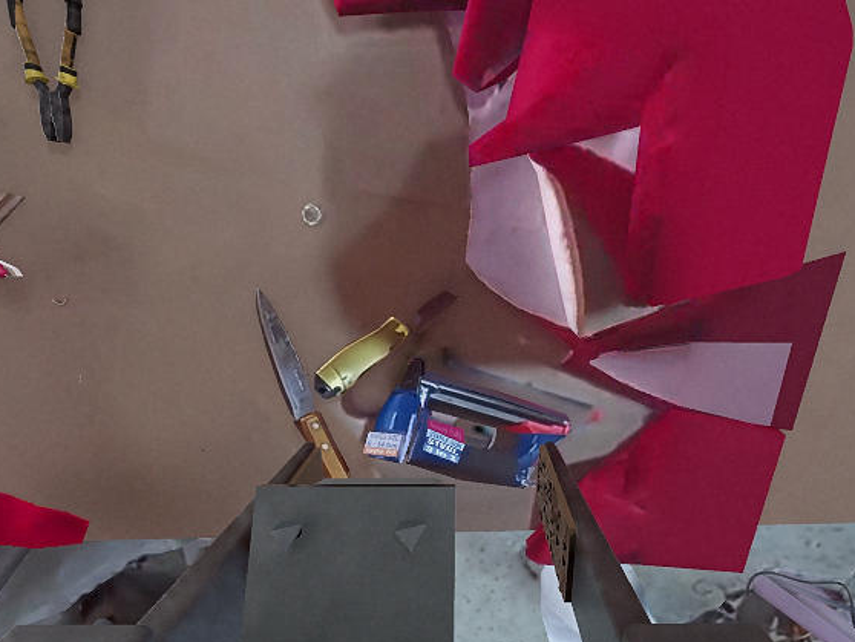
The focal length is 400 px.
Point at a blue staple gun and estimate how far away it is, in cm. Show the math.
Position in the image: (498, 463)
Edges: (450, 477), (487, 387)
Apparent size = √((487 - 450)² + (477 - 387)²) = 97 px
Physical size ≈ 12.7 cm
Distance from the camera = focal length · physical size / apparent size = 400 · 12.7 / 97 = 52.4 cm
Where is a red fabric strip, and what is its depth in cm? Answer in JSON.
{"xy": [3, 515], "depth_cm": 55.2}
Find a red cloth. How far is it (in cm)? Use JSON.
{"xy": [802, 302], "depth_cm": 47.9}
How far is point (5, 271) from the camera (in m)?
0.45
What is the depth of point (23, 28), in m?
0.42
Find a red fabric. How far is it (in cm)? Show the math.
Position in the image: (665, 517)
Edges: (585, 476), (764, 505)
Apparent size = √((764 - 585)² + (505 - 476)²) = 181 px
Physical size ≈ 23.7 cm
Distance from the camera = focal length · physical size / apparent size = 400 · 23.7 / 181 = 52.4 cm
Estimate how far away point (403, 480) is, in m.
0.07
